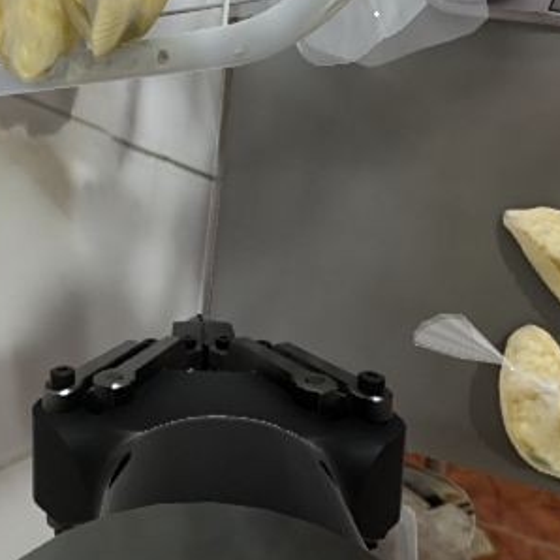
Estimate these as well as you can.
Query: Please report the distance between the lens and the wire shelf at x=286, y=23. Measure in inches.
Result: 9.1in
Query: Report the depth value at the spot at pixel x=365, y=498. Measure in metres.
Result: 0.118m
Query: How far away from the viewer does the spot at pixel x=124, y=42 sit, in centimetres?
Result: 25.0cm
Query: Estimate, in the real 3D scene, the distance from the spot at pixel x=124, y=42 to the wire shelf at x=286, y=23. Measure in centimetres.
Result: 9.5cm
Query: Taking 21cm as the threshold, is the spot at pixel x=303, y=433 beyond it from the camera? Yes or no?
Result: no
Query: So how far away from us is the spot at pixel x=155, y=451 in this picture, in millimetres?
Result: 88mm
